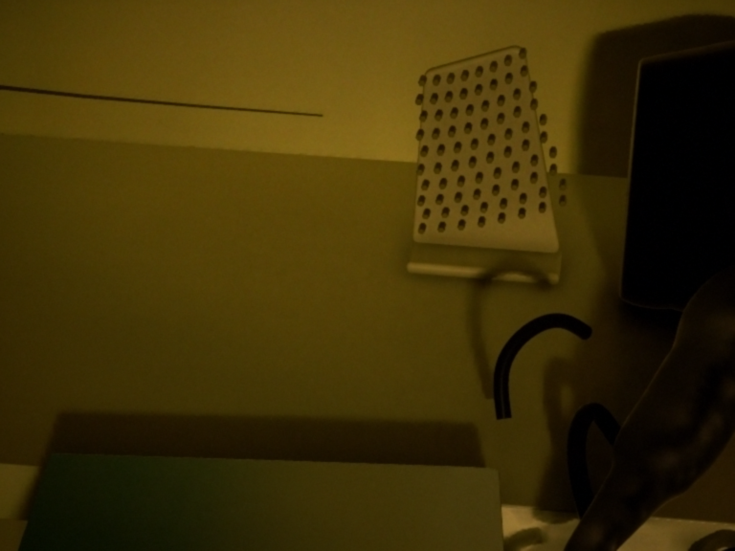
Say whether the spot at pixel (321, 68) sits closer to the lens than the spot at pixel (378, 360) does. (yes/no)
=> No
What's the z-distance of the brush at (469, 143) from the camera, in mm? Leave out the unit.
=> 742
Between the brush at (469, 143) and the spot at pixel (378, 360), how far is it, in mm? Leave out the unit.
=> 107
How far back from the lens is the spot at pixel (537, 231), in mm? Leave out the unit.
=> 753
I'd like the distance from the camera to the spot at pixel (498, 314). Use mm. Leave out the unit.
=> 715
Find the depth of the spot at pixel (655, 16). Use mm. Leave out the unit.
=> 817
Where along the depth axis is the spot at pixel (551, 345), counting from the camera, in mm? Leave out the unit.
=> 692
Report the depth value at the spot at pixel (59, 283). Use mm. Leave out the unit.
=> 726
